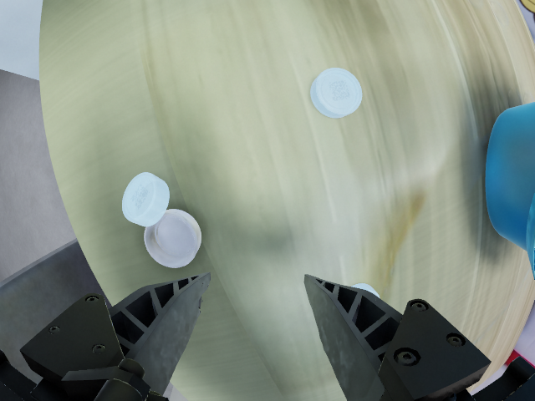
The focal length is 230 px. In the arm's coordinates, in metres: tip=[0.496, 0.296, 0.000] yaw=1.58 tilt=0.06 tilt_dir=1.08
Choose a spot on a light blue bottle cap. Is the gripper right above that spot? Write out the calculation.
Light blue bottle cap: pixel (138, 196)
Spot straight below the gripper: (255, 245)
Offset right in the picture: about -0.072 m
Offset up in the picture: about 0.037 m
Picture right, in the arm's axes = (cos(yaw), sin(yaw)) = (cos(1.58), sin(1.58)) = (-0.009, 1.000)
Picture up, in the arm's axes = (-sin(yaw), cos(yaw)) = (-1.000, -0.009)
Move = offset right * picture right + offset up * picture up = -0.072 * (-0.009, 1.000) + 0.037 * (-1.000, -0.009) = (-0.036, -0.072) m
New position = tip + move = (0.496, 0.296) + (-0.036, -0.072) = (0.460, 0.224) m
Length of the move = sqrt((-0.036)^2 + (-0.072)^2) = 0.080 m
Lined up (within 0.02 m)? 0.080 >= 0.02, so no
